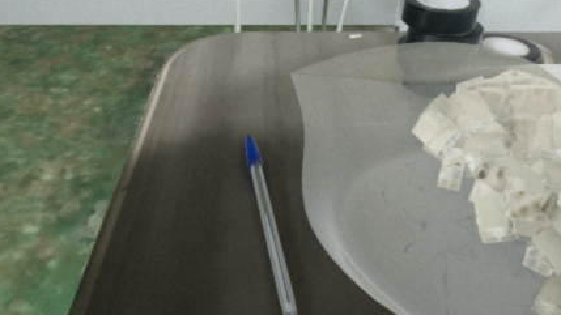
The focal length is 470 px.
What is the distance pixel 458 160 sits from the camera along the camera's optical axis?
324 millimetres

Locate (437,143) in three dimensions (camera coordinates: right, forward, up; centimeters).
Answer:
(10.1, 31.5, 1.0)

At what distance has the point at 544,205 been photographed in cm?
25.0

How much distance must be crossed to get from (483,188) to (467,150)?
0.084 ft

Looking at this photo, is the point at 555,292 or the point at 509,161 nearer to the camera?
the point at 555,292

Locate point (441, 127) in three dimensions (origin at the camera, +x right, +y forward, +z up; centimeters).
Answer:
(10.2, 31.1, 2.0)

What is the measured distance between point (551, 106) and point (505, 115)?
26 millimetres

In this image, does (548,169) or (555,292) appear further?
(548,169)

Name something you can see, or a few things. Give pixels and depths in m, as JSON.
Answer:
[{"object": "blue capped clear pen", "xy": [273, 251], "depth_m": 0.268}]

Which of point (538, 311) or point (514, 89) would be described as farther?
point (514, 89)

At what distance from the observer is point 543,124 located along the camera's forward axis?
29.0 cm

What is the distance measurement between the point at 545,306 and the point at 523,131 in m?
0.108

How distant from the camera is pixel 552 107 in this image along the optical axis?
0.978ft

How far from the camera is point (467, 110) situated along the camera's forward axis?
1.000 feet

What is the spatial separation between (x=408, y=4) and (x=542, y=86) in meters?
0.141

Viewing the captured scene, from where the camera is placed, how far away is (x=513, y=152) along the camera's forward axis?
1.017ft

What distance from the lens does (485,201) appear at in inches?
11.25

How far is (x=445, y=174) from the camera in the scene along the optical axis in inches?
12.80
